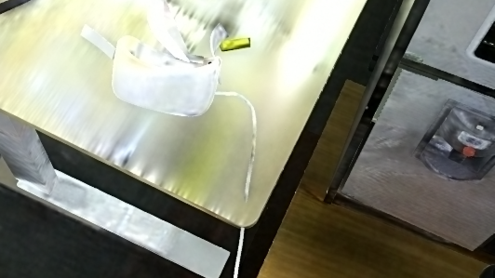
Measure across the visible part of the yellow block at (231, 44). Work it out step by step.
Actual span ≈ 5.4 cm
Edges: (219, 46), (250, 42)
Apparent span = √((250 - 219)² + (46 - 42)²) = 31 px
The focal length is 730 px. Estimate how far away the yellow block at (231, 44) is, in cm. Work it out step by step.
Distance = focal length · actual span / apparent span = 730 · 5.4 / 31 = 127.2 cm
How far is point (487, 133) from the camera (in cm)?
100.7
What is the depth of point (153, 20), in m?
1.25
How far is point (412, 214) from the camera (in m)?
1.39
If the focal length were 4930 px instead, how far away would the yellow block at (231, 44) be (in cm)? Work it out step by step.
Distance = focal length · actual span / apparent span = 4930 · 5.4 / 31 = 858.8 cm
